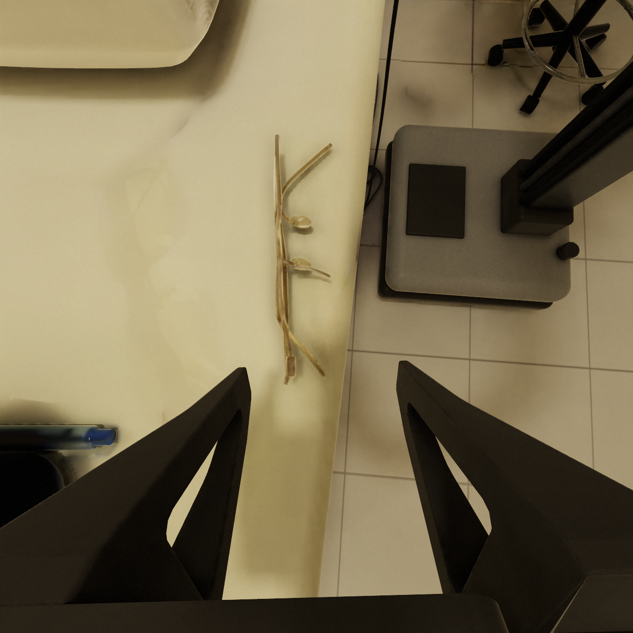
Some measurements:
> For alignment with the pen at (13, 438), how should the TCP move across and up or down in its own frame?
Left 0.151 m, then down 0.053 m
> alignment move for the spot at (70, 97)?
Left 0.150 m, then up 0.092 m
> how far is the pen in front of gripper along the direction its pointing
About 0.015 m
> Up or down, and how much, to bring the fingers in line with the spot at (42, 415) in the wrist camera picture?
Down 0.052 m
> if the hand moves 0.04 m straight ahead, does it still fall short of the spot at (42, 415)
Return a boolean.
False
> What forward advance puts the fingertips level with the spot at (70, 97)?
About 0.147 m
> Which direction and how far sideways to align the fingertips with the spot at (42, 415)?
Left 0.146 m
